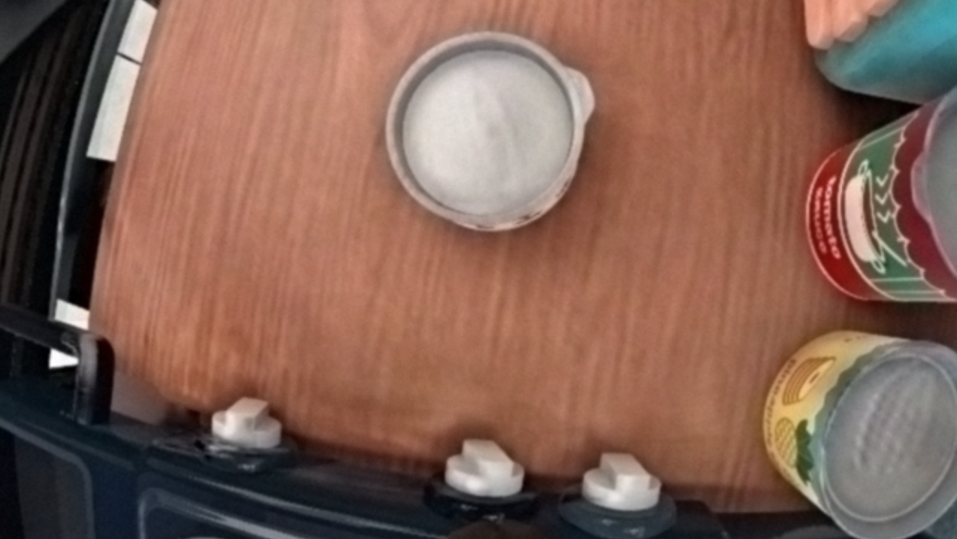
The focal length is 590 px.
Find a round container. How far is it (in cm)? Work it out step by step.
Pixel: (503, 138)
Edge pixels: (454, 222), (516, 35)
Size in pixels = √((516 - 454)² + (222 - 35)²) = 197 px
Actual size ≈ 6.7 cm
Distance from the camera = focal length · actual size / size in pixels = 590 · 6.7 / 197 = 20.1 cm
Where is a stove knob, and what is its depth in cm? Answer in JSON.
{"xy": [497, 471], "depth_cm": 17.9}
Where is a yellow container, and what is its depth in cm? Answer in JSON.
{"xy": [886, 477], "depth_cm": 14.6}
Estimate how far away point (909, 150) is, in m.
0.137
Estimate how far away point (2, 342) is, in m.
0.212
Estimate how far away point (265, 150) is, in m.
0.237
